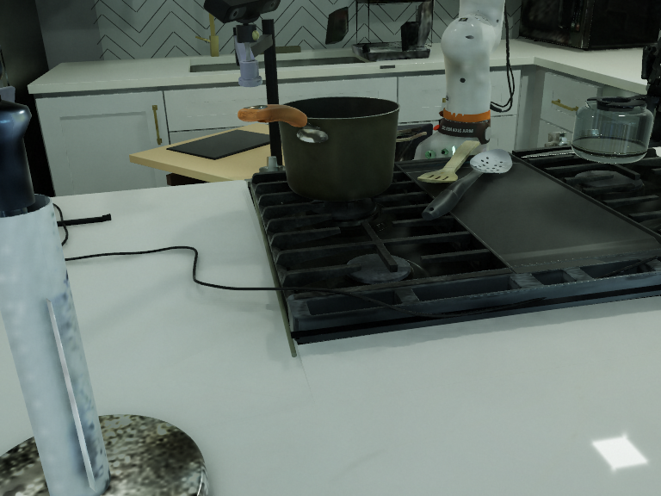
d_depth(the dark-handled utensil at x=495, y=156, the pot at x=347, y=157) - 8.9 inches
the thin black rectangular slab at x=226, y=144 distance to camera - 85.9 inches
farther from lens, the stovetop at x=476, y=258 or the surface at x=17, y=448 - The stovetop at x=476, y=258
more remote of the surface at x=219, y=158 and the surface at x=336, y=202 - The surface at x=219, y=158
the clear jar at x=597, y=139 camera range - 41.5 inches
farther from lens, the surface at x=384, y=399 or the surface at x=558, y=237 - The surface at x=558, y=237
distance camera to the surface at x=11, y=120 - 13.6 inches
